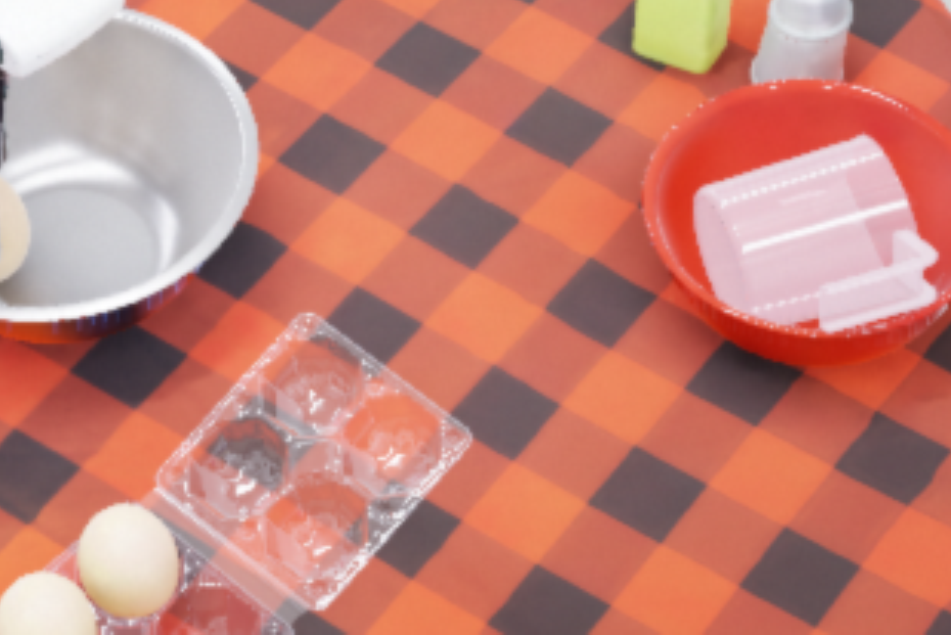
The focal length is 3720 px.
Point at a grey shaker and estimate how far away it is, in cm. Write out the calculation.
Pixel: (814, 29)
Endpoints: (767, 19), (846, 31)
Size in pixels = √((846 − 767)² + (31 − 19)²) = 80 px
Physical size ≈ 4.0 cm
Distance from the camera = focal length × physical size / size in pixels = 3720 × 4.0 / 80 = 186.0 cm
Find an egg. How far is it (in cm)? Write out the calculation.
Pixel: (145, 553)
Endpoints: (89, 523), (166, 600)
Size in pixels = √((166 − 89)² + (600 − 523)²) = 109 px
Physical size ≈ 5.0 cm
Distance from the camera = focal length × physical size / size in pixels = 3720 × 5.0 / 109 = 170.6 cm
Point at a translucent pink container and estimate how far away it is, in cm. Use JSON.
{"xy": [811, 219], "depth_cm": 172.9}
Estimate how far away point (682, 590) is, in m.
1.681
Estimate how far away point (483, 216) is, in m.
1.830
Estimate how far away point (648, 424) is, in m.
1.743
